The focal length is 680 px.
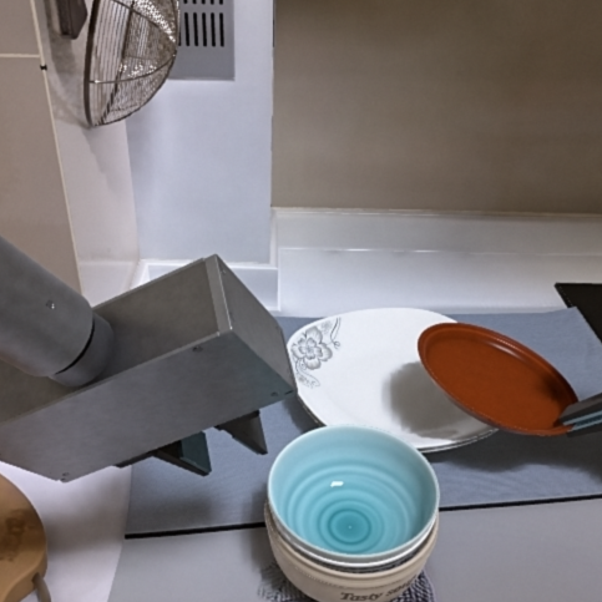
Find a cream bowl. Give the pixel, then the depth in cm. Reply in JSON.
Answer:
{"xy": [340, 592], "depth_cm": 44.7}

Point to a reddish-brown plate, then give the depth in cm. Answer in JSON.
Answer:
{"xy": [486, 369], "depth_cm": 61.8}

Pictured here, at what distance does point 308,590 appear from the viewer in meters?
0.46

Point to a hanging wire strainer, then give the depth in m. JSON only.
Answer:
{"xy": [171, 45], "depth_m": 0.542}

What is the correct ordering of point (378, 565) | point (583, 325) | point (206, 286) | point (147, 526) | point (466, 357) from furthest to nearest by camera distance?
point (583, 325)
point (466, 357)
point (147, 526)
point (378, 565)
point (206, 286)

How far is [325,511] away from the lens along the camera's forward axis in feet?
1.68

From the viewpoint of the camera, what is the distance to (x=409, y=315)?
0.74 m

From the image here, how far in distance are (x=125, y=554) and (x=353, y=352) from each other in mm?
312

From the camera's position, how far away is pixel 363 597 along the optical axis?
450mm

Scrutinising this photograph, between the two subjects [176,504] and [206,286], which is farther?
[176,504]

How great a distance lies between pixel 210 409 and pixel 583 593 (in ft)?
1.11

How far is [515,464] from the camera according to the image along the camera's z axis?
1.995ft

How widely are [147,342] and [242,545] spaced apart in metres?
0.28

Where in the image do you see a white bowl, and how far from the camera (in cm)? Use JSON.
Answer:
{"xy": [359, 566], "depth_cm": 43.2}

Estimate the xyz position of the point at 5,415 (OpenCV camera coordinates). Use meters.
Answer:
(-0.141, 0.055, 0.318)

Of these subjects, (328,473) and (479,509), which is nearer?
(328,473)

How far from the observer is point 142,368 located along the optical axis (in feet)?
0.99

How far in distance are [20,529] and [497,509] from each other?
15.03 inches

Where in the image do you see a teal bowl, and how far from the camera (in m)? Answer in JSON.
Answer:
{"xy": [328, 476], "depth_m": 0.530}

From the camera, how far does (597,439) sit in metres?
0.64

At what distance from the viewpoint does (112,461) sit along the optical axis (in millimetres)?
378

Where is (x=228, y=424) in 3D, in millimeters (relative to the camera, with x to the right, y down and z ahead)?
(-41, 70, 379)
